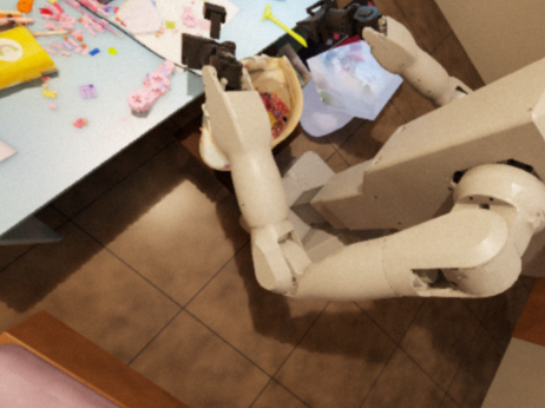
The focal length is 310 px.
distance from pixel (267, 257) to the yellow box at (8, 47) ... 0.67 metres
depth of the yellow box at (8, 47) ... 0.77 metres
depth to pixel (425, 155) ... 0.53 metres
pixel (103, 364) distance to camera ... 1.36 metres
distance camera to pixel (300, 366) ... 1.69 metres
